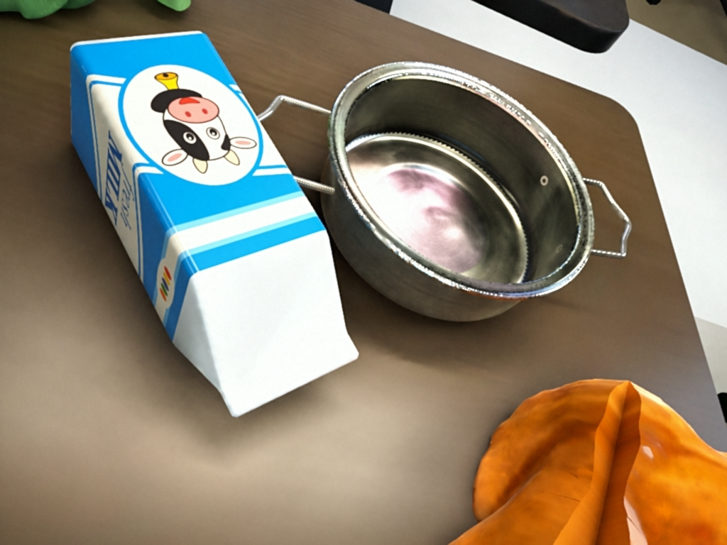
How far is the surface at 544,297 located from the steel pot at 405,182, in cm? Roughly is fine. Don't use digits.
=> seven centimetres
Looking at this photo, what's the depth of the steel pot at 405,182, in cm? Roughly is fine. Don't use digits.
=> twenty-four centimetres
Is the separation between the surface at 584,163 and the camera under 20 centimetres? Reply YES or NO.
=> NO
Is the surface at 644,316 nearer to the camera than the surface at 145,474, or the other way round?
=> the surface at 145,474
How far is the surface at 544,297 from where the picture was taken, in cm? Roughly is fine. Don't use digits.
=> twenty-three centimetres
